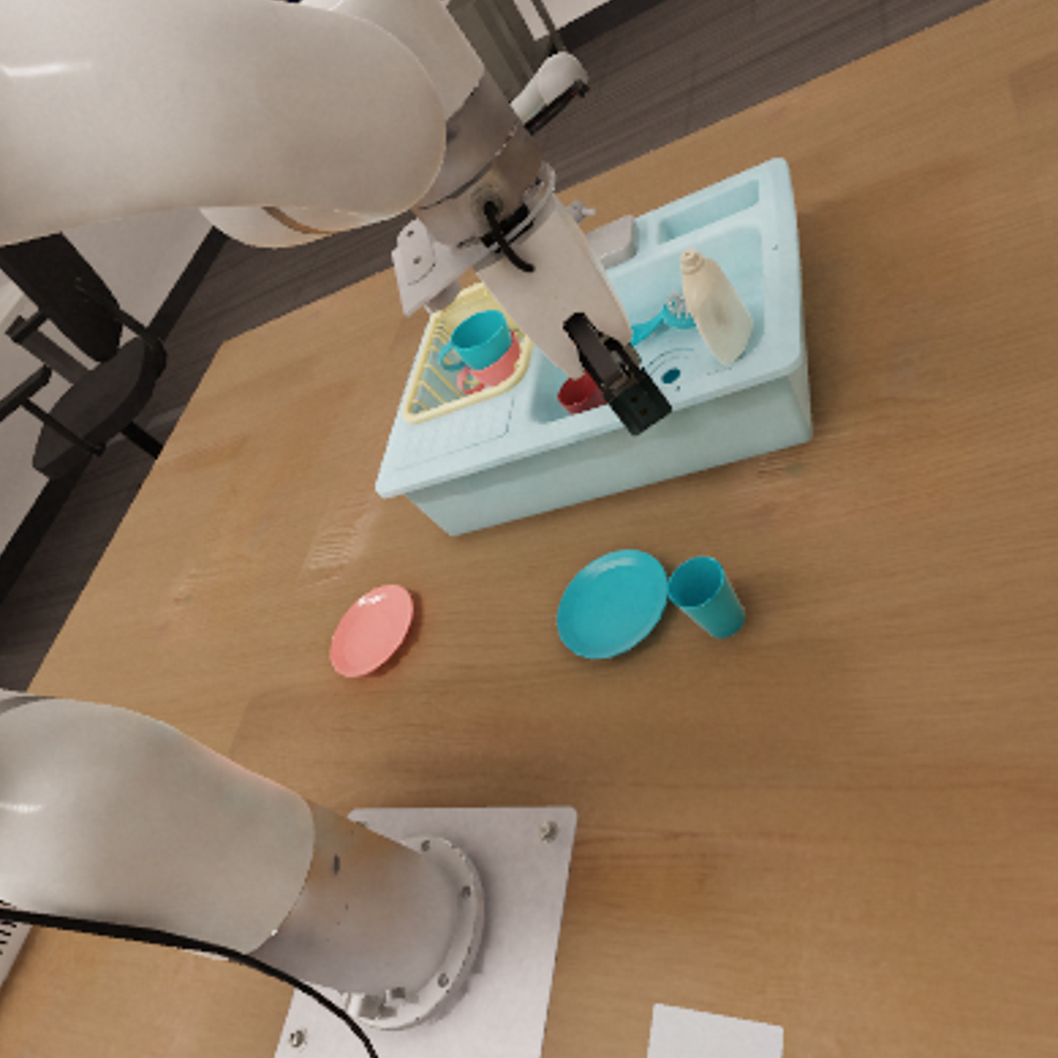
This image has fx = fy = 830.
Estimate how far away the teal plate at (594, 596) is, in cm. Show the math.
Real span ≈ 9.8 cm
Edges: (568, 648), (656, 560)
Span in pixels = √((656 − 568)² + (648 − 560)²) = 124 px
Distance from the camera = focal length × real span / span in pixels = 830 × 9.8 / 124 = 65.6 cm
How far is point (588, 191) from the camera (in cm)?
109.7
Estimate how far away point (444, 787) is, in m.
0.656
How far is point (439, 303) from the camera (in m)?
0.505
